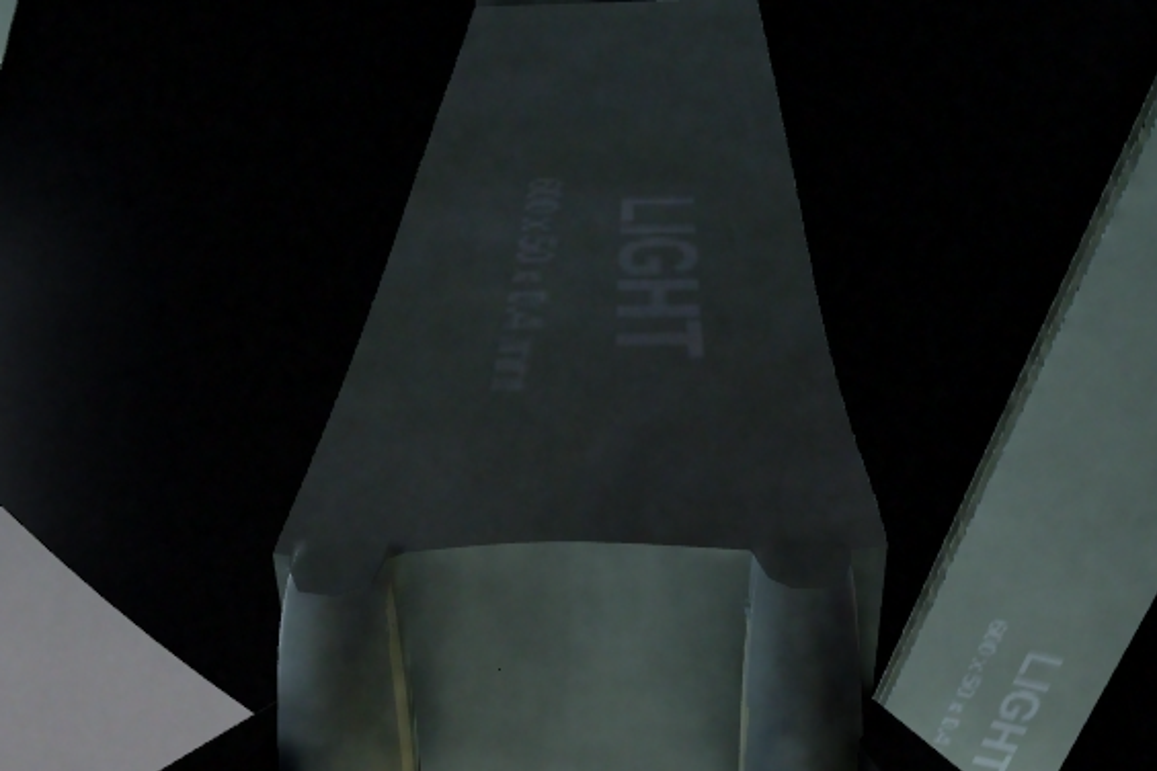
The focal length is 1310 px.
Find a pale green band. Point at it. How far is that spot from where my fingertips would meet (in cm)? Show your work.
Where the fingertips would meet: at (581, 742), depth ≈ 12.9 cm
Pale green band: at (639, 751), depth ≈ 12.5 cm
Forward = object depth - fingertip depth = 12.5 - 12.9 = -0.4 cm
Right of the fingertips ≈ 0.6 cm
Down from the fingertips ≈ 0.0 cm
Distance = √(forward² + right² + down²) = √((-0.4)² + 0.6² + 0.0²) = 0.7 cm
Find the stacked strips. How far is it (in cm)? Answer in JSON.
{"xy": [1053, 333], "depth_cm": 28.1}
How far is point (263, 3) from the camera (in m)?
0.254
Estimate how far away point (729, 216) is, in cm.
16.4
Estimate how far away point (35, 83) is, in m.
0.260
